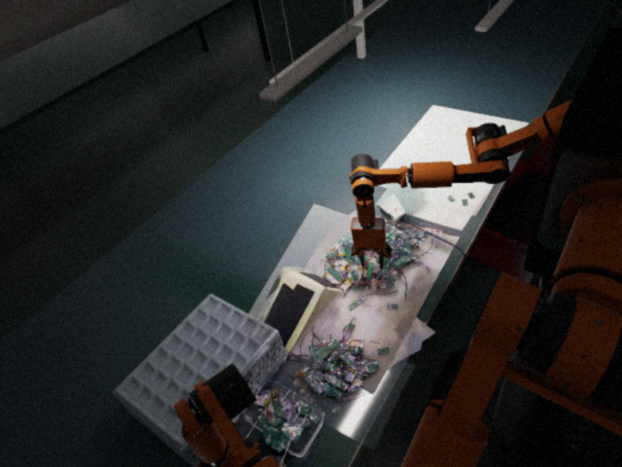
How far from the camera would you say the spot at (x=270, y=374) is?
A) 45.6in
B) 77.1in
A)
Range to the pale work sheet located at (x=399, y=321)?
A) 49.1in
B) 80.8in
A)
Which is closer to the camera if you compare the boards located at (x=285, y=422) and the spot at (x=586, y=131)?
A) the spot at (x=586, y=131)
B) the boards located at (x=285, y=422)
A)
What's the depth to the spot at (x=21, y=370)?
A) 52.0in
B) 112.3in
A)
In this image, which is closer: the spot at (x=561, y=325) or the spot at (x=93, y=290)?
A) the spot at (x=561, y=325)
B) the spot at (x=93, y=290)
A)
